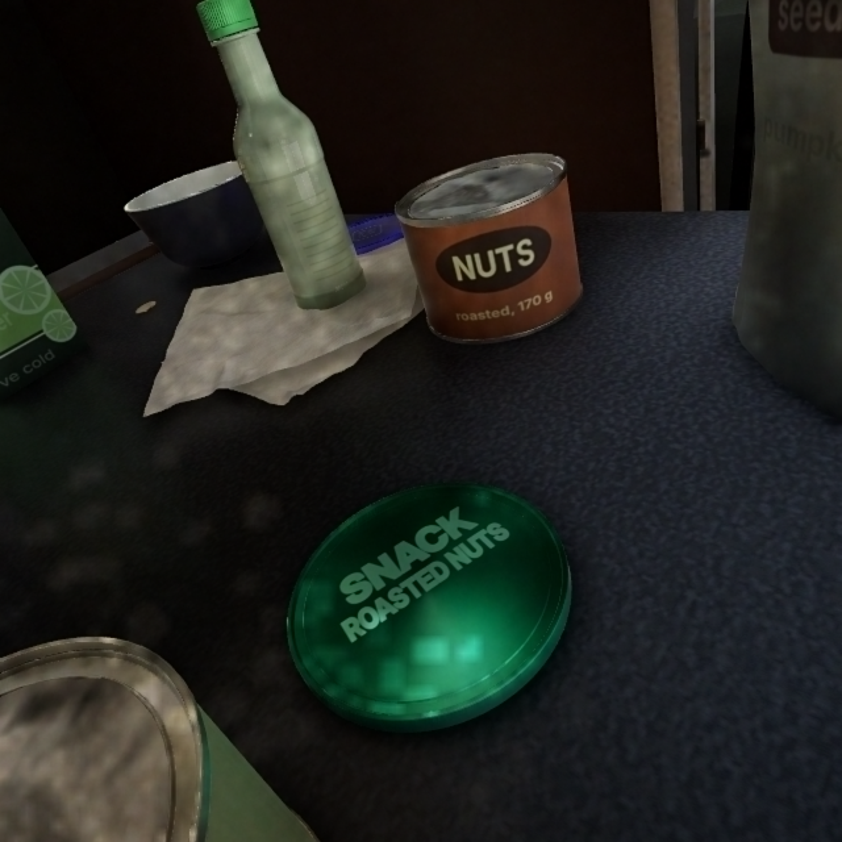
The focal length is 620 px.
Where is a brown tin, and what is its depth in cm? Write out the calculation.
Position in the image: (494, 221)
Edges: (414, 271), (573, 231)
Size in the image = sqrt((573 - 414)**2 + (271 - 231)**2) = 164 px
Physical size ~ 7.8 cm
Depth = focal length * physical size / size in the image = 620 * 7.8 / 164 = 29.5 cm
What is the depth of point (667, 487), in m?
0.199
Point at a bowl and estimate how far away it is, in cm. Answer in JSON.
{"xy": [215, 234], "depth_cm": 50.0}
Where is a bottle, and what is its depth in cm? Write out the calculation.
Position in the image: (283, 148)
Edges: (247, 183), (323, 157)
Size in the image = sqrt((323 - 247)**2 + (183 - 157)**2) = 80 px
Physical size ~ 4.4 cm
Depth = focal length * physical size / size in the image = 620 * 4.4 / 80 = 34.1 cm
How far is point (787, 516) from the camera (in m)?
0.178
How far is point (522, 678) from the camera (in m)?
0.155
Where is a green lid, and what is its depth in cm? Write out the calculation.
Position in the image: (365, 638)
Edges: (300, 672), (561, 541)
Size in the image = sqrt((561 - 300)**2 + (672 - 541)**2) = 292 px
Physical size ~ 8.4 cm
Depth = focal length * physical size / size in the image = 620 * 8.4 / 292 = 17.8 cm
